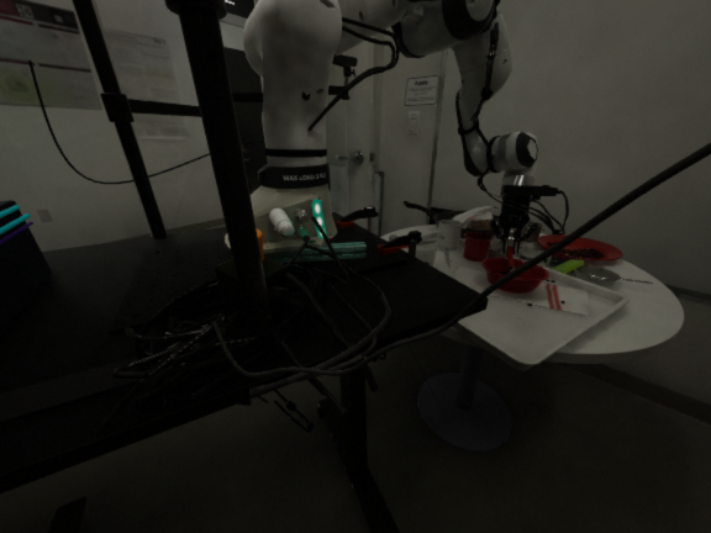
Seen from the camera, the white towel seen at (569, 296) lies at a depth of 74.5 cm.
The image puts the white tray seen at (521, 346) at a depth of 58.1 cm.
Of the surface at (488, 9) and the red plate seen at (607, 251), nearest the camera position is the surface at (488, 9).
